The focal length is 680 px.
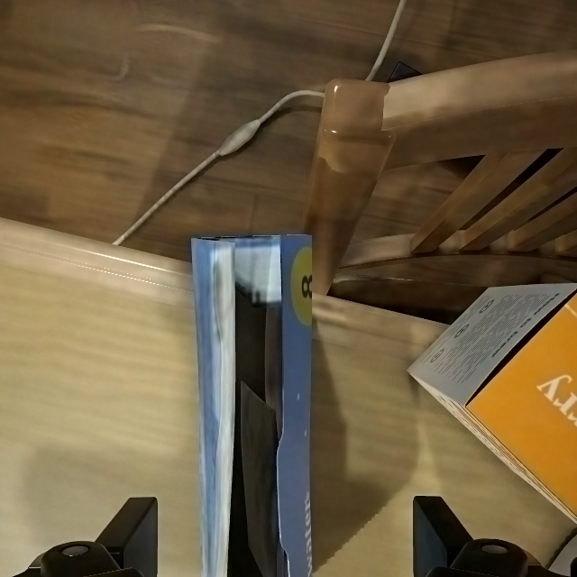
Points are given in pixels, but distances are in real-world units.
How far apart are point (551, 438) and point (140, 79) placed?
104.1cm

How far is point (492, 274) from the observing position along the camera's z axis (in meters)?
1.155

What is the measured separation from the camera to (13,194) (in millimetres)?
1151

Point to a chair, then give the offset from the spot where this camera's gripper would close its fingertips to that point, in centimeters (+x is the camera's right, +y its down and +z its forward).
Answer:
[395, 131], offset (4.8, -13.3, 12.5)

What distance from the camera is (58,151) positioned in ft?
3.780

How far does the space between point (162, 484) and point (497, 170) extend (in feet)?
0.882

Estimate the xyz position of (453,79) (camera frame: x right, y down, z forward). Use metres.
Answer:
(0.073, -0.092, 0.299)

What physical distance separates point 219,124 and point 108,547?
1074 mm

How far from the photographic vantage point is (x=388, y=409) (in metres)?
0.401

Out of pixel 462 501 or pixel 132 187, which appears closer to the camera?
pixel 462 501

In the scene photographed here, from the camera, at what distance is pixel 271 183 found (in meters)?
1.154

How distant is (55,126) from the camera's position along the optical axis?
115.2 centimetres

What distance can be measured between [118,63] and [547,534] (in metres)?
1.021

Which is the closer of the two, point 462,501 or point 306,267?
point 306,267

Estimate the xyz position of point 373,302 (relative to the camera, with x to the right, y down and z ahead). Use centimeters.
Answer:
(9.1, 1.5, 72.3)

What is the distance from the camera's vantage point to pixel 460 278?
1.154m

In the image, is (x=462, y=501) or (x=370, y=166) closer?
(x=370, y=166)

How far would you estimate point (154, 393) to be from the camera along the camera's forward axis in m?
0.400
